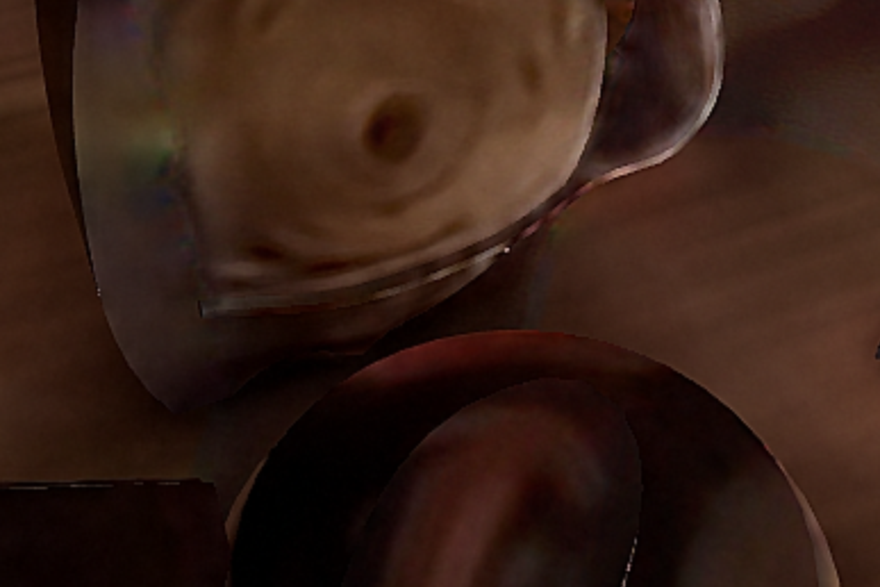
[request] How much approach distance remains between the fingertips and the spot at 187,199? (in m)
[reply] 0.074 m.
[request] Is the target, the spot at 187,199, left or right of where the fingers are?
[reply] The answer is left.
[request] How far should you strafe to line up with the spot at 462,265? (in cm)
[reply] Should be 1.7 cm to the left.
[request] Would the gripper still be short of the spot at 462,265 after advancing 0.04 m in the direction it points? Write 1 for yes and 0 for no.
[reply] 1
